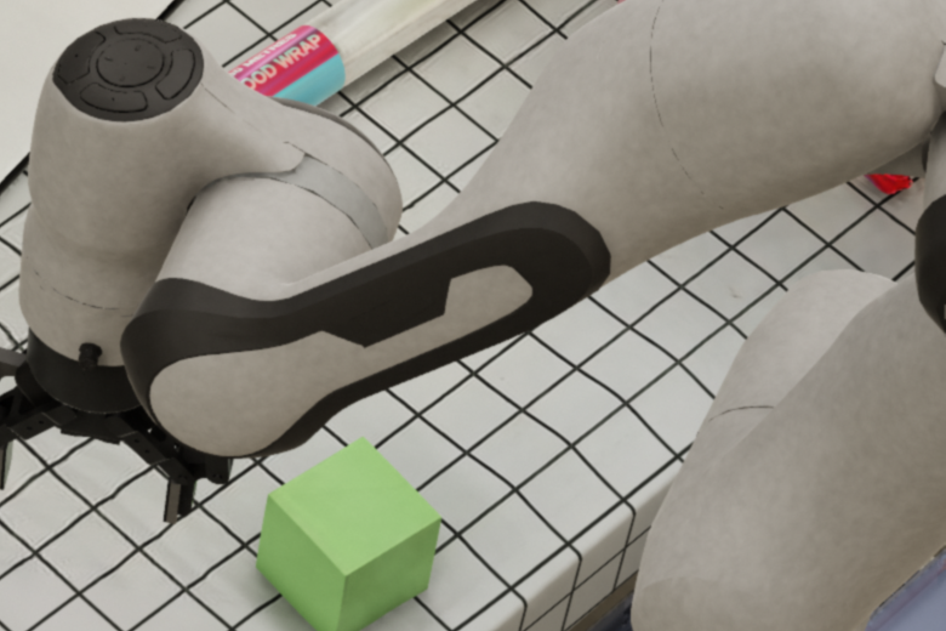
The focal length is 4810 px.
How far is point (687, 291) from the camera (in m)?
2.917
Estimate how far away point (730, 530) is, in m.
2.306
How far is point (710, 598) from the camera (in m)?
2.303
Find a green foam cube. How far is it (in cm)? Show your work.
Location: (334, 513)
Opposite edges: (286, 599), (409, 483)
Size in pixels = sqrt((409 - 286)^2 + (599 - 483)^2) = 169 px
Real size: about 9.9 cm
Depth = focal length * real size / size in pixels = 4810 * 9.9 / 169 = 281.8 cm
